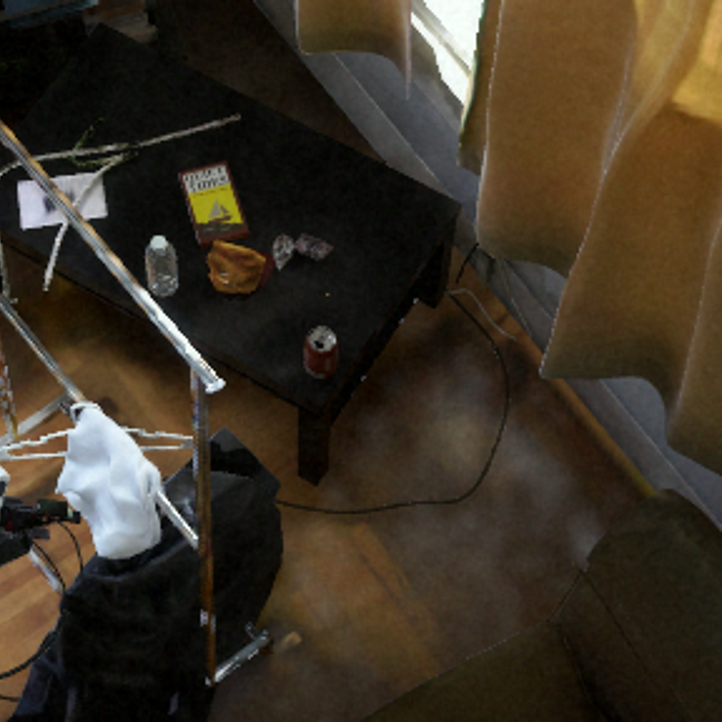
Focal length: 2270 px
<question>How far does the crumpled golden-brown wrapper at (246, 269) lie from the point of view of this shot (m)? A rough figure will do. Just the number.</question>
<answer>4.6</answer>
<question>How much jaw opening does the crumpled golden-brown wrapper at (246, 269) require (m)? A rough figure will do. Just the number.</question>
<answer>0.1</answer>
<question>For this image, determine the depth of the clear water bottle. I need it in m. A rough figure will do. Just the number.</question>
<answer>4.6</answer>
